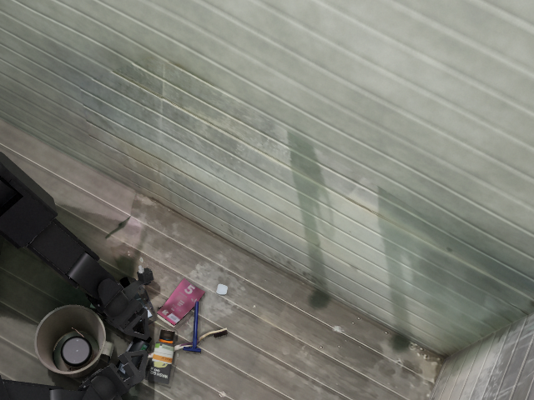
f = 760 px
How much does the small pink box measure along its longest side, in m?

approximately 0.11 m

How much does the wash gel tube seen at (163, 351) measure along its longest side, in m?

approximately 0.09 m

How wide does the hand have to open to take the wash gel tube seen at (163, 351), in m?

approximately 0.04 m

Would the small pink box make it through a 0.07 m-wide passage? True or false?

true

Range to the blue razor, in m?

approximately 1.71 m

